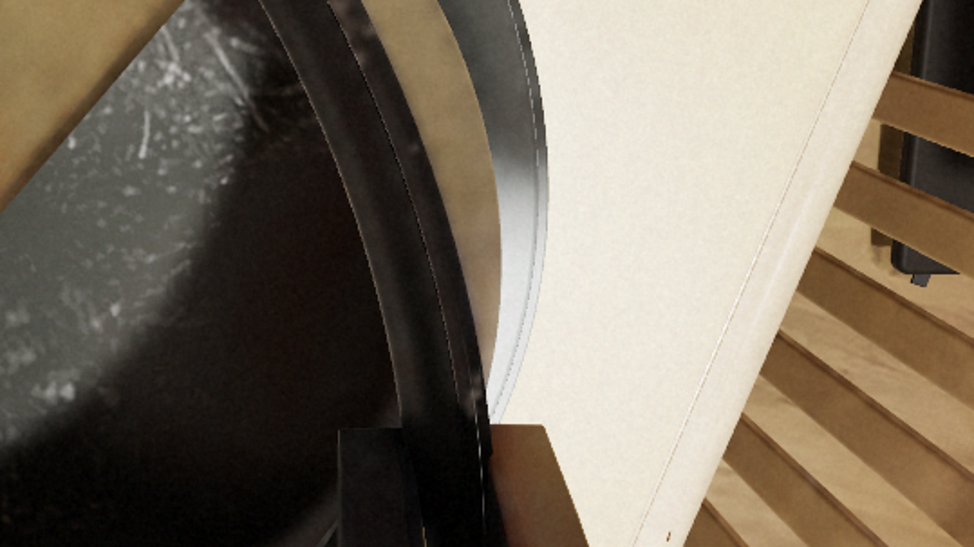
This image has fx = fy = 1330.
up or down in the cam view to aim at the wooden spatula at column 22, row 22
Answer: up
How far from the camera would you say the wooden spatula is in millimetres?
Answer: 141 millimeters
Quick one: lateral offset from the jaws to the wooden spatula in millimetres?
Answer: left: 44 millimeters
